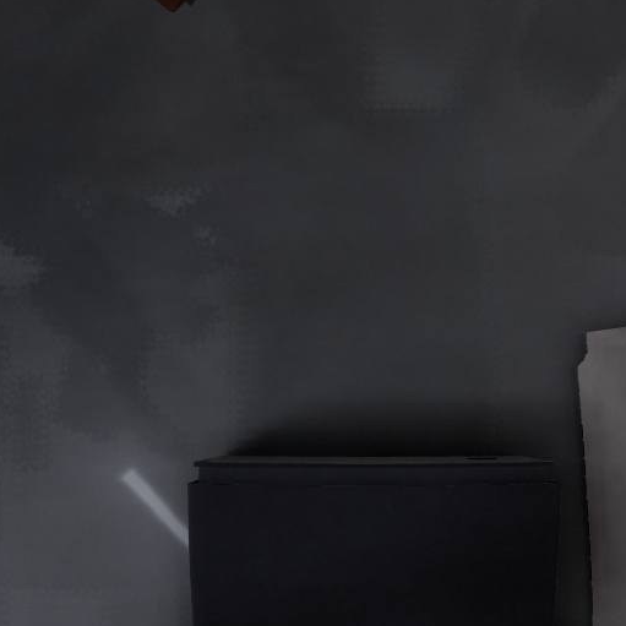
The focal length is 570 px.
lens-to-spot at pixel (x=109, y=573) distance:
122 millimetres
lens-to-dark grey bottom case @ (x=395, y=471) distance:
98 millimetres
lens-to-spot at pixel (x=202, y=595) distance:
95 millimetres
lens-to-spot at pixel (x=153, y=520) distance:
124 millimetres
